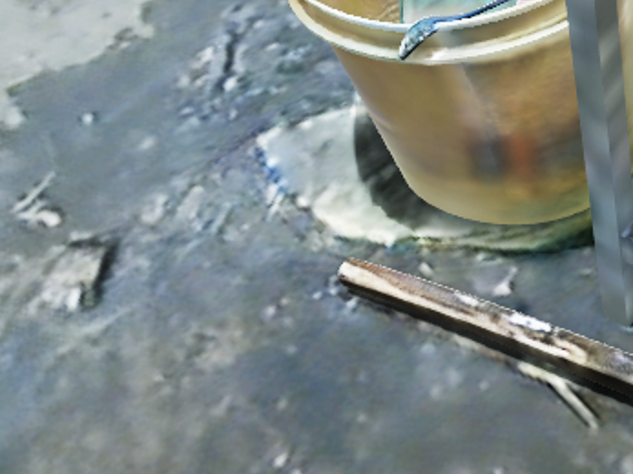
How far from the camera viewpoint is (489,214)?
51.42 inches

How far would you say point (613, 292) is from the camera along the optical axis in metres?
1.204

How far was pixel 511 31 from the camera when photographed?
111.2 centimetres

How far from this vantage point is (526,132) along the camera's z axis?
1.206 metres

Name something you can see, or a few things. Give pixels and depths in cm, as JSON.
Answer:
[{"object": "long wooden strip", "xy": [599, 363], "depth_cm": 117.3}]

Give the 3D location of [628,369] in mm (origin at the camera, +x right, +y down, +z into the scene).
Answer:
(225, 95, 1162)

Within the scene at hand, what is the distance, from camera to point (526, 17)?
1.102 metres

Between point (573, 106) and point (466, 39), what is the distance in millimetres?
125

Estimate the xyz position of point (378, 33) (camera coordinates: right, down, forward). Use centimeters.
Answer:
(4.4, -14.4, 114.0)

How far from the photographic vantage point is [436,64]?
3.763 ft

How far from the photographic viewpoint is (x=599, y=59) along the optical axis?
1.003 m

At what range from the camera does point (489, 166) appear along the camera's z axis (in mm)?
1246
